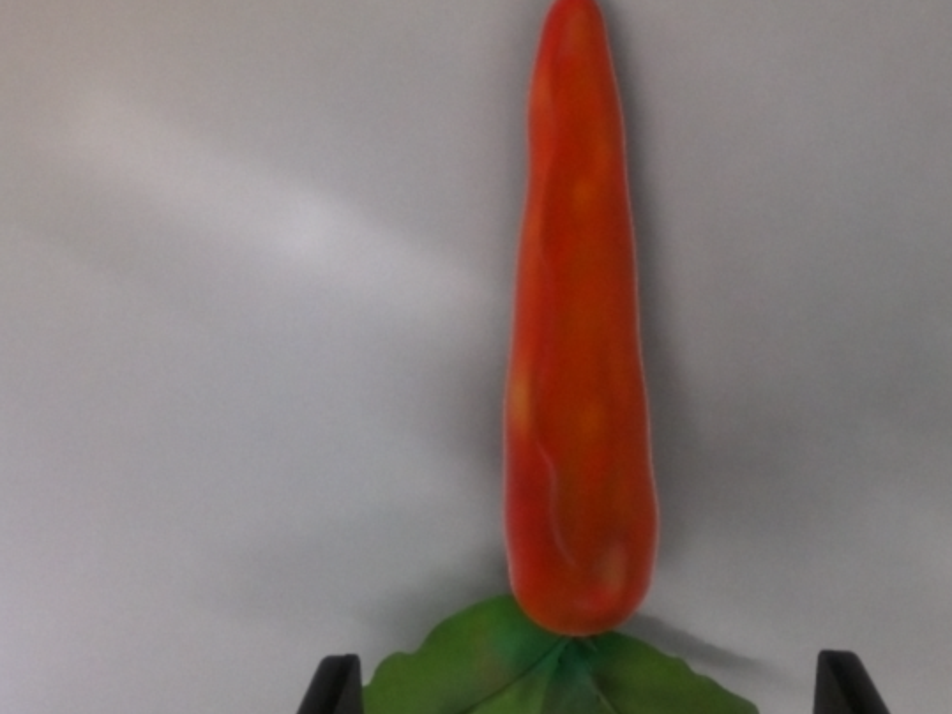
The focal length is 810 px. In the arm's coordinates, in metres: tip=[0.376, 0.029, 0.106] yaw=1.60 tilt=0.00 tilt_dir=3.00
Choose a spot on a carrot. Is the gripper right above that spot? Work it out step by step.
Carrot: pixel (560, 478)
Where the gripper would land: (582, 547)
Error right in the image ≈ -0.006 m
Error up in the image ≈ 0.017 m
Image right, in the arm's axes = (cos(yaw), sin(yaw)) = (cos(1.60), sin(1.60)) = (-0.029, 1.000)
Image up, in the arm's axes = (-sin(yaw), cos(yaw)) = (-1.000, -0.029)
Move = error right · image right + error up · image up = -0.006 · (-0.029, 1.000) + 0.017 · (-1.000, -0.029) = (-0.017, -0.006) m
New position = tip + move = (0.376, 0.029) + (-0.017, -0.006) = (0.359, 0.023) m
Distance to move = √((-0.017)² + (-0.006)²) = 0.018 m
Lined up (within 0.02 m)? 0.018 < 0.02, so yes
